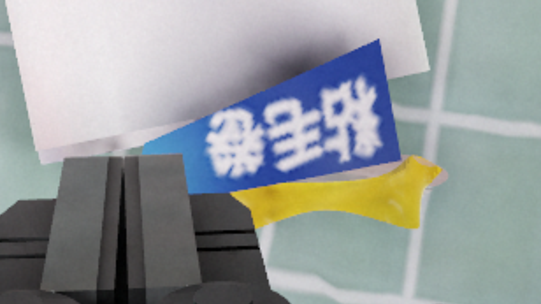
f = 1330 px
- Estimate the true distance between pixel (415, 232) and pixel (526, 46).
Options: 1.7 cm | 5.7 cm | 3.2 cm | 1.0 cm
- 5.7 cm
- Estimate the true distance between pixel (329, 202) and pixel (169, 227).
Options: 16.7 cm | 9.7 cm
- 16.7 cm
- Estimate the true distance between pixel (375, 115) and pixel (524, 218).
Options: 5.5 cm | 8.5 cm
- 8.5 cm
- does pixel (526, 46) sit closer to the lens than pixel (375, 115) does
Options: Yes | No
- No
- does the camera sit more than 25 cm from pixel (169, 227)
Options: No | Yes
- No
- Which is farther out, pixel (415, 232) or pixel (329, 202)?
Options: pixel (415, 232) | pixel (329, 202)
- pixel (415, 232)
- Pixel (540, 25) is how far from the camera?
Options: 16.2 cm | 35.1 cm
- 35.1 cm
